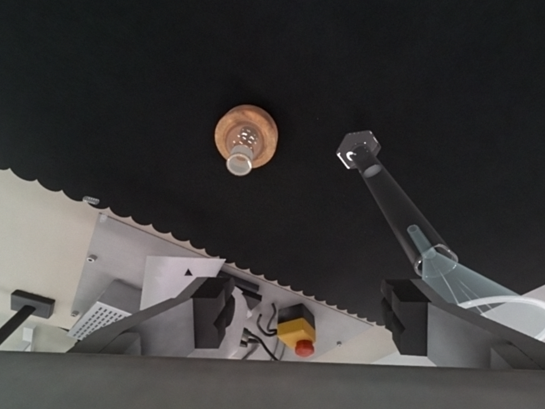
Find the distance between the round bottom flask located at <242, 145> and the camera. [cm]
22.7 centimeters
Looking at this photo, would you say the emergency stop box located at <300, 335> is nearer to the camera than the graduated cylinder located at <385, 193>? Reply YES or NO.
NO
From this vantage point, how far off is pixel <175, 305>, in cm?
7.4 centimeters
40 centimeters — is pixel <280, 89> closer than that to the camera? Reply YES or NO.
YES
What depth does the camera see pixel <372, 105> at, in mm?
248 millimeters
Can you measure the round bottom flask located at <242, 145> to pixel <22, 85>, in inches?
11.7 inches
